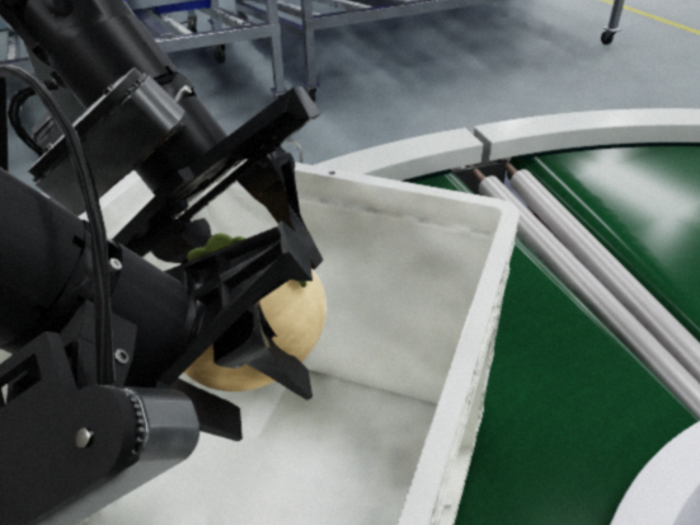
Guess how far the point at (x=170, y=341) is from the lens. Answer in a sentence.
=> I'd estimate 257 millimetres.
How far is the point at (x=287, y=351) from where the picture was taken? Answer in a sentence.
=> It's about 321 millimetres away.
Estimate the real-world distance between the point at (x=244, y=369) and the point at (x=219, y=327). Answer in a sentence.
=> That's roughly 71 millimetres.
Can you tell how far the point at (x=219, y=327) is from the camera? Answer in a sentence.
=> The camera is 253 millimetres from the point at (x=219, y=327).
What is the distance between the camera and the point at (x=283, y=362)? Tell me briefly.
=> Close to 312 millimetres.
From where the camera stands, is the point at (x=586, y=315) or the point at (x=244, y=369) closer? Tell me briefly.
=> Should be the point at (x=244, y=369).
If I'm looking through this camera, how far away is the point at (x=696, y=520)? Tell me briefly.
=> 576 millimetres.
How far do you reckon the point at (x=586, y=315) is from the point at (x=283, y=362)? Answer in a sentence.
=> That's roughly 486 millimetres.
